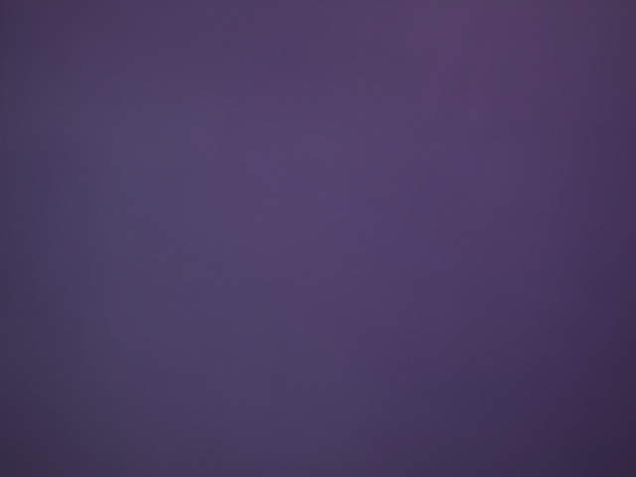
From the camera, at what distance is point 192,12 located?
17.4cm

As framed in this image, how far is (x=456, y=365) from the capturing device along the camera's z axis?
14.4cm

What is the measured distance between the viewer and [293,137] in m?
0.161

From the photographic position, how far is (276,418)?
0.157 meters

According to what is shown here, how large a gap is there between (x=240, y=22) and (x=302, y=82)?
2.6 cm

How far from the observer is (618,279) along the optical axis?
0.134 metres

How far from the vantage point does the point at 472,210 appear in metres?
0.145

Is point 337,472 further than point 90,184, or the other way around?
point 90,184

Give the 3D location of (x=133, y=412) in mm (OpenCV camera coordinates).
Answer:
(-50, 47, 170)

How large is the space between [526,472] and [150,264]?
10.7cm

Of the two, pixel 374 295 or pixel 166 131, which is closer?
pixel 374 295

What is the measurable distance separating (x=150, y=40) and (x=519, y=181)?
10.8 cm

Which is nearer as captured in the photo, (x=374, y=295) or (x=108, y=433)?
(x=374, y=295)

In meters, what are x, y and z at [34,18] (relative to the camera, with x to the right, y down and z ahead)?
(-0.086, -0.067, 0.192)

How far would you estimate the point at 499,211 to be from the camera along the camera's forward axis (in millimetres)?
143

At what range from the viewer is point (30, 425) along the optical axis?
0.181 meters

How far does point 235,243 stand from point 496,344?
0.070 meters

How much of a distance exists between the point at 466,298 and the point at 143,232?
89mm

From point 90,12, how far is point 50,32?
0.050 ft

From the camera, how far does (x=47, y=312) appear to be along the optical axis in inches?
7.17

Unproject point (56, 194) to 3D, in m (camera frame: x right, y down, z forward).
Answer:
(-0.077, -0.013, 0.184)
